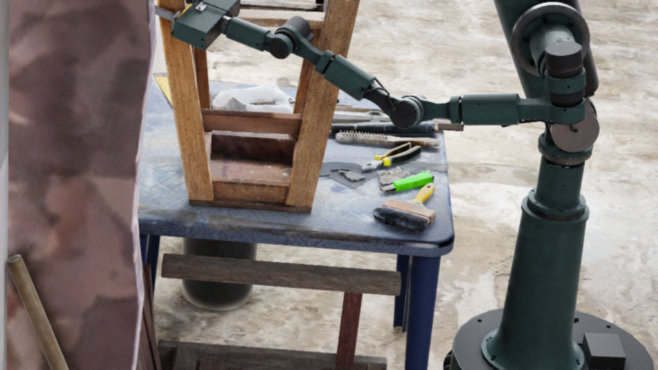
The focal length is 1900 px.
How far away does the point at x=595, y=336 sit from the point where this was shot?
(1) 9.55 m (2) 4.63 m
2

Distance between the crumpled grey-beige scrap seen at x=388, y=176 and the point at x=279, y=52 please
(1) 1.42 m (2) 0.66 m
2

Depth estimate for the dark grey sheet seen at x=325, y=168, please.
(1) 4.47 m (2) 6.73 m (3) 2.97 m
1

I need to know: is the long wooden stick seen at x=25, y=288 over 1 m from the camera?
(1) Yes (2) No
1

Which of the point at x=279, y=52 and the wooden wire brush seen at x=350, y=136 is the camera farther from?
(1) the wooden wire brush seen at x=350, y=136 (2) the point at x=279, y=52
1

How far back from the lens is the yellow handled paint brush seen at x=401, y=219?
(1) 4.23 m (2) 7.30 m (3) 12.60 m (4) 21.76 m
1

